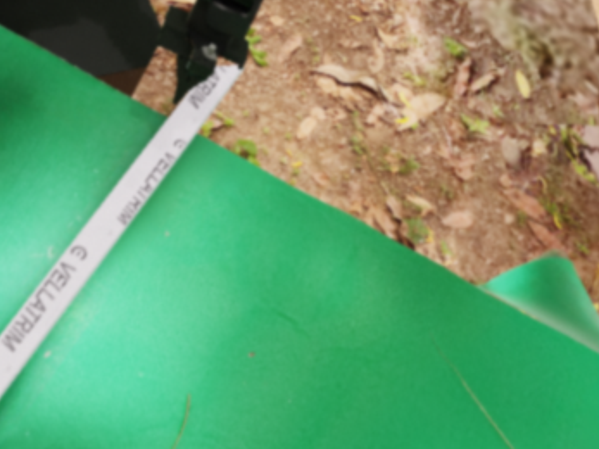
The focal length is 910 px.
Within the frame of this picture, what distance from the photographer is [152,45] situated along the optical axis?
1.90 m

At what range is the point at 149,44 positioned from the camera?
1.90 m

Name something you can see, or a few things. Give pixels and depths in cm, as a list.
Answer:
- long white trim profile [142, 185]: 115.7 cm

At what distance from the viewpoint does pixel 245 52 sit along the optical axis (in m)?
1.09

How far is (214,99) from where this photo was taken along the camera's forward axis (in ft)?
4.05

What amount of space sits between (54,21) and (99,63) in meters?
0.12

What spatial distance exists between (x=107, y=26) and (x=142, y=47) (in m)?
0.08

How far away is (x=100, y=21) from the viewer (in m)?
1.87

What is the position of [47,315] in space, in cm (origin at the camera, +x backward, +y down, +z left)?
(-106.6, 10.1, 28.1)

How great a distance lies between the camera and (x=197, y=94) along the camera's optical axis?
122.7cm

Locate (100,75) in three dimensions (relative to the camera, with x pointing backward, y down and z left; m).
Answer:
(-1.838, -0.295, 0.388)

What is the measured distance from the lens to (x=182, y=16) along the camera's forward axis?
108.8 centimetres

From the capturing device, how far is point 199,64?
3.267 feet
